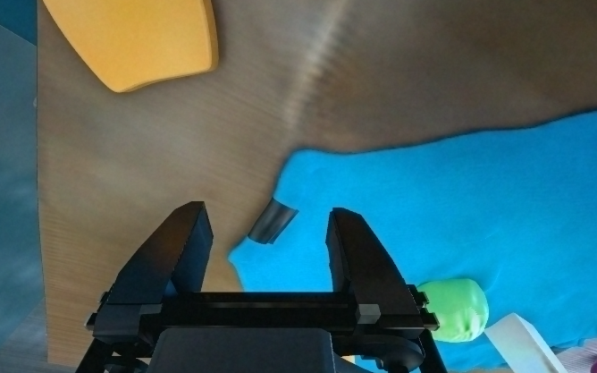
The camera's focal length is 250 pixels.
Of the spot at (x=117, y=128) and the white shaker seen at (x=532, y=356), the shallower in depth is the spot at (x=117, y=128).
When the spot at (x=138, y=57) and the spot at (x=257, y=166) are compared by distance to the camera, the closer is the spot at (x=138, y=57).
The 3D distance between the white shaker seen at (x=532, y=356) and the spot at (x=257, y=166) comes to 10.3 inches.
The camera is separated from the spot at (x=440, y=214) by 6.3 inches.
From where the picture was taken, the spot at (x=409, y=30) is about 4.3 inches away.
